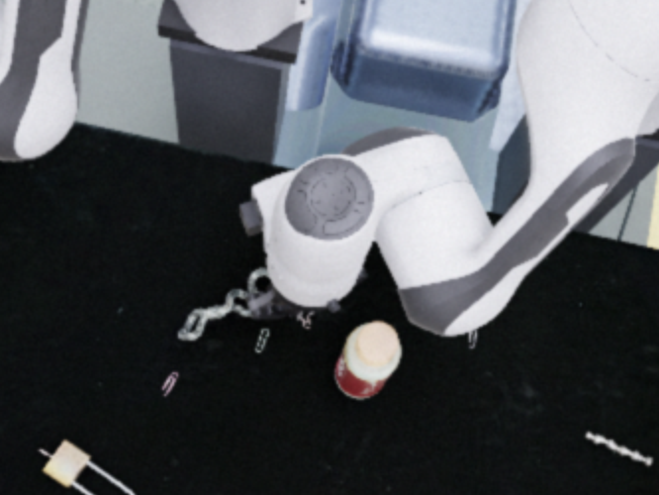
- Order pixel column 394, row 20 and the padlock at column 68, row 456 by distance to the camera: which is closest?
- The nearer one is the padlock at column 68, row 456.
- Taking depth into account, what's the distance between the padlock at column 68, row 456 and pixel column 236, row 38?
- The distance is about 0.52 m.
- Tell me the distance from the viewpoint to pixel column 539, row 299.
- Pixel column 539, row 299 sits about 1.23 m away.
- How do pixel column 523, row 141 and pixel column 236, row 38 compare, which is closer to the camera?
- Pixel column 236, row 38 is nearer.
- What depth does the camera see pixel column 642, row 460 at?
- 1.18 m, roughly.
